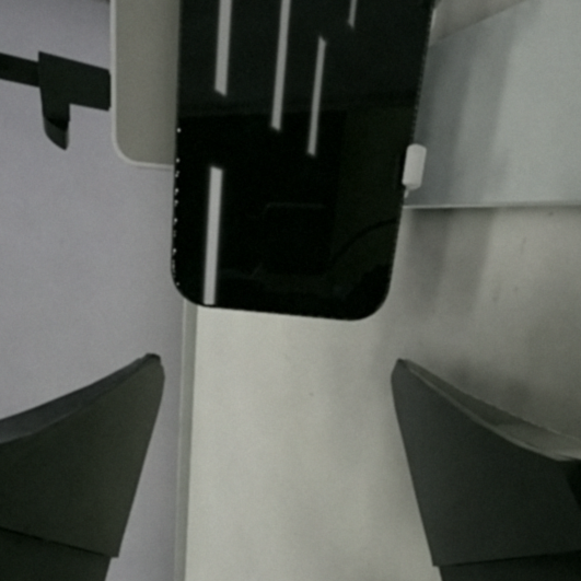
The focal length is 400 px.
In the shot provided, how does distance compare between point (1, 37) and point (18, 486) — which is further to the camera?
point (1, 37)

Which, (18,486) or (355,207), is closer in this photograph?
(18,486)

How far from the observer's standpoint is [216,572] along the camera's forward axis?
17.63 inches

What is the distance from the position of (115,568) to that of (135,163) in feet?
2.08

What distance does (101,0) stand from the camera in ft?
1.44

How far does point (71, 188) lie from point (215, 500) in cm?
38.7

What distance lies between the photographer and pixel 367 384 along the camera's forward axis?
217 mm

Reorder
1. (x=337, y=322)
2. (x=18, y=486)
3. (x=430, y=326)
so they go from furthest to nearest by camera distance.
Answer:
(x=337, y=322) > (x=430, y=326) > (x=18, y=486)

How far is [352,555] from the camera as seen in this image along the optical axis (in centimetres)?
22.2

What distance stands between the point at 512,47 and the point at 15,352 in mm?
515

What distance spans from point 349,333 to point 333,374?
31 millimetres

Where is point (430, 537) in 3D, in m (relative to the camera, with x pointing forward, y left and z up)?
(0.114, -0.042, -0.074)

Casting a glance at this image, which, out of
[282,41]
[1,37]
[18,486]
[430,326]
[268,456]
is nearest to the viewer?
[18,486]

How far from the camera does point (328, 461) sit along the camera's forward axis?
24.7cm

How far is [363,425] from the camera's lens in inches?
8.58

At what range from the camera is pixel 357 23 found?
4.88 inches

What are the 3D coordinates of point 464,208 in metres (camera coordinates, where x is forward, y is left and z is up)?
(0.168, -0.070, 0.032)

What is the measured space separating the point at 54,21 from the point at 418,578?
554 millimetres

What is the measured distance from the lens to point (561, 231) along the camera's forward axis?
134 millimetres

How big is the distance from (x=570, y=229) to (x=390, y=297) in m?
0.09

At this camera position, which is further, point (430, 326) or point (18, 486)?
point (430, 326)

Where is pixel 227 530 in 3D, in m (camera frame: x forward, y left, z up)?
(0.415, 0.069, -0.262)

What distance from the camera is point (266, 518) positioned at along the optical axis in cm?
32.7
